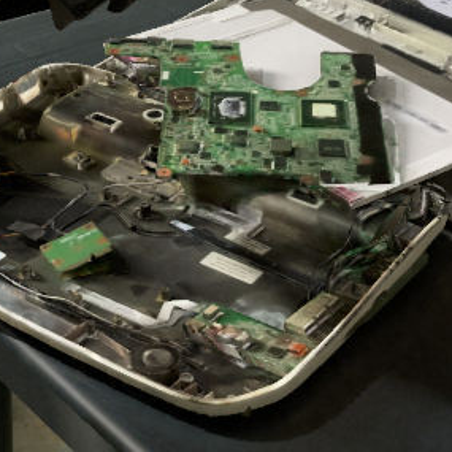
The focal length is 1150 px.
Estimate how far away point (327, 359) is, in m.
0.54
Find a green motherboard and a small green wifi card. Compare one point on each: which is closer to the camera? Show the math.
Green motherboard: at (219, 111), depth ≈ 66.4 cm
Small green wifi card: at (88, 246), depth ≈ 58.3 cm
Depths: 58.3 < 66.4
Closer to the camera: small green wifi card
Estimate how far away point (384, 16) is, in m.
0.80
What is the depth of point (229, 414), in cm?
49.0
